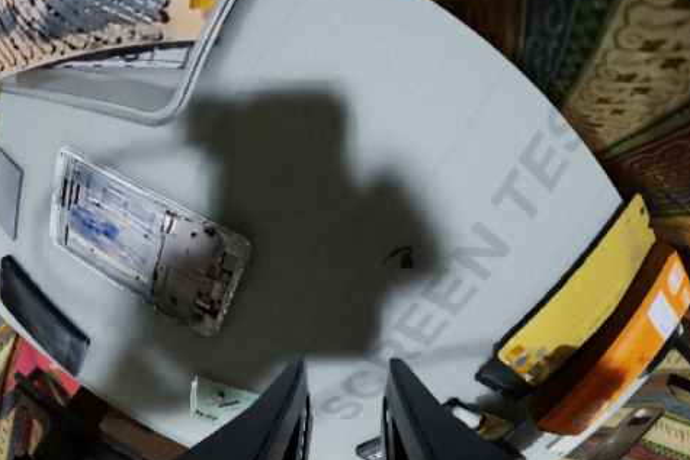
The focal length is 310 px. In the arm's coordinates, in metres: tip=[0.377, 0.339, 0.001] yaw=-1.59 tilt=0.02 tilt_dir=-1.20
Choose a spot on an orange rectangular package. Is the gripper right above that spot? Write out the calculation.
Orange rectangular package: at (631, 341)
Where the gripper would land: (342, 277)
Offset right in the image ≈ 0.206 m
Offset up in the image ≈ -0.040 m
Image right, in the arm's axes = (cos(yaw), sin(yaw)) = (cos(-1.59), sin(-1.59)) = (-0.019, -1.000)
Image up, in the arm's axes = (-sin(yaw), cos(yaw)) = (1.000, -0.019)
Move = offset right × image right + offset up × image up = 0.206 × (-0.019, -1.000) + (-0.040) × (1.000, -0.019) = (-0.044, -0.205) m
Target = tip + move = (0.377, 0.339) + (-0.044, -0.205) = (0.333, 0.134) m
Length of the move = √((-0.044)² + (-0.205)²) = 0.210 m
Lined up (within 0.02 m)? 0.210 ≥ 0.02, so no
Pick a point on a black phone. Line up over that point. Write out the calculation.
Black phone: at (18, 283)
Where the gripper would land: (342, 277)
Offset right in the image ≈ -0.253 m
Offset up in the image ≈ -0.008 m
Image right, in the arm's axes = (cos(yaw), sin(yaw)) = (cos(-1.59), sin(-1.59)) = (-0.019, -1.000)
Image up, in the arm's axes = (-sin(yaw), cos(yaw)) = (1.000, -0.019)
Move = offset right × image right + offset up × image up = -0.253 × (-0.019, -1.000) + (-0.008) × (1.000, -0.019) = (-0.003, 0.253) m
Target = tip + move = (0.377, 0.339) + (-0.003, 0.253) = (0.374, 0.592) m
Length of the move = √((-0.003)² + 0.253²) = 0.253 m
Lined up before the move (within 0.02 m)? 0.253 ≥ 0.02, so no
